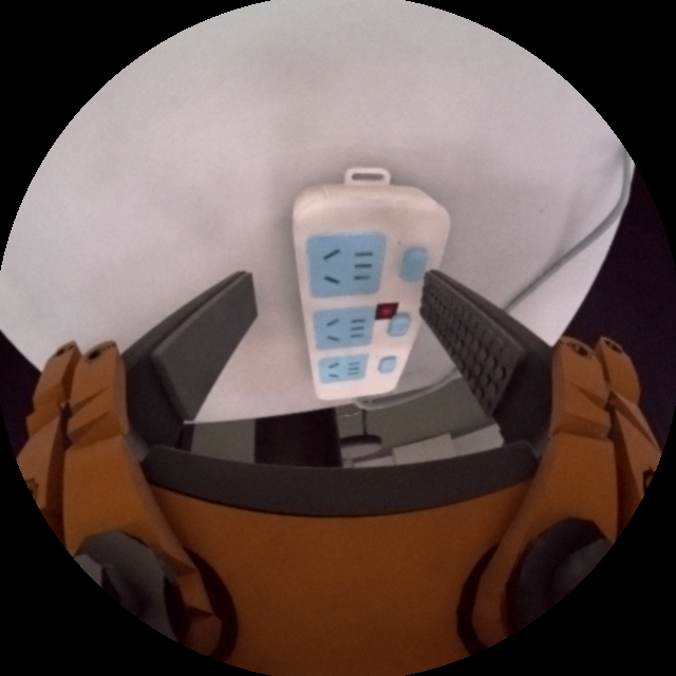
Question: How far is the white power strip at (352,356) from me, looking through this camera? Report lengths in mm.
Answer: 156

Question: How far is the point at (345,241) from me, looking through this camera? Report lengths in mm.
Answer: 93

Question: Estimate the camera's range to the point at (537,372). Report lengths in mm.
Answer: 35

Question: Depth estimate for the point at (220,369), please. Report lengths in mm.
Answer: 65

Question: What's the spatial distance between the white power strip at (352,356) and the point at (380,286)? Report lengths in mm.
Answer: 57

Question: How far off is the point at (321,296) from the point at (406,258)? Report lengths in mm.
Answer: 44

